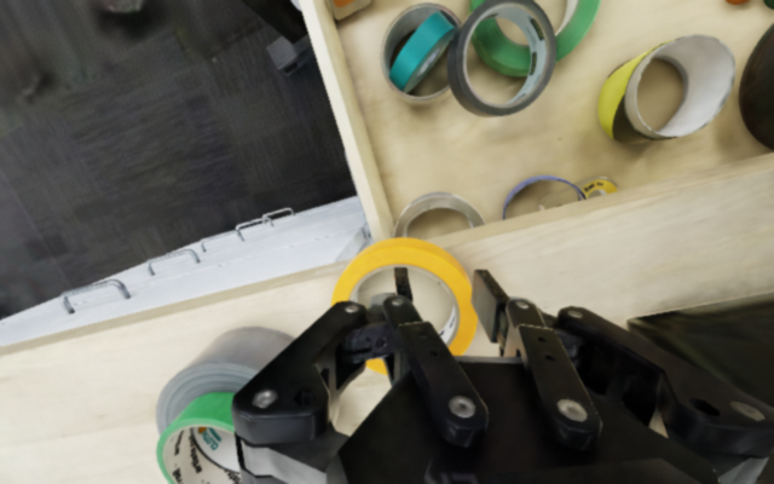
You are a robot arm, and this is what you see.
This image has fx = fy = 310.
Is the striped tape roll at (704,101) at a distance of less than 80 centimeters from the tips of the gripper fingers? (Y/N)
Y

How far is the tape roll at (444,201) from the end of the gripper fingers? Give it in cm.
17.0 centimeters in a straight line.

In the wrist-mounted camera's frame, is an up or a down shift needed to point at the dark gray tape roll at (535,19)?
Move up in the image.

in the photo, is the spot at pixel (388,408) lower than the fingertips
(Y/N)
Y.

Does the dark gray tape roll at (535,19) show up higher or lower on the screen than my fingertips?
The dark gray tape roll at (535,19) is higher in the 2D image.

